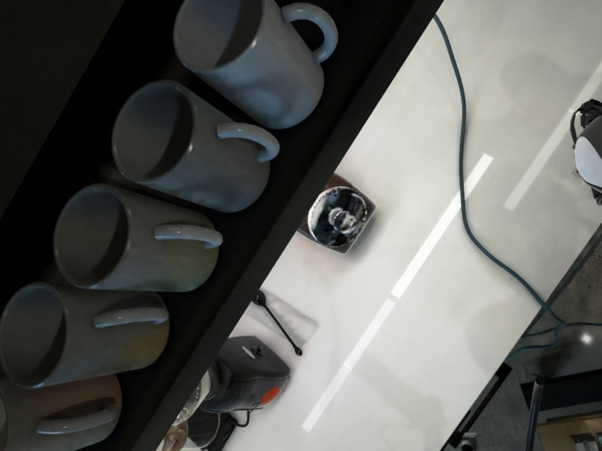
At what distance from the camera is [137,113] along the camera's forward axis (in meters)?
0.353

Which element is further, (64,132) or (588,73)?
(588,73)

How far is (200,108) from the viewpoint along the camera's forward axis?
31.9 cm

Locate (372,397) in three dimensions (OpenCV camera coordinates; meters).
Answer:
(0.158, 0.379, 0.986)

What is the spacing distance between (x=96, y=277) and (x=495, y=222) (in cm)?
82.1

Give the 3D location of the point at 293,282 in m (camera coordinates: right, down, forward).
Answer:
(-0.020, 0.140, 1.104)

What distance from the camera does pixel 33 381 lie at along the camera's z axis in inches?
13.20

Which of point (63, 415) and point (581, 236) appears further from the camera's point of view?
point (581, 236)

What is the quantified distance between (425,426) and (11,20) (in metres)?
0.966

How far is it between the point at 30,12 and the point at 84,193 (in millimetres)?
253

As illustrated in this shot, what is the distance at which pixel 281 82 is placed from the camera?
1.144 feet

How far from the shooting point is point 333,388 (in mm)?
1023

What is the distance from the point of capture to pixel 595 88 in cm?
90.9

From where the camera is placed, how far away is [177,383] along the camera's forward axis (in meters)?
0.427

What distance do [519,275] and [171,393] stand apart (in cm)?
74.8

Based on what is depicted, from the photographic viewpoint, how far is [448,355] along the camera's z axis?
36.96 inches

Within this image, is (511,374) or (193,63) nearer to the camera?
(193,63)
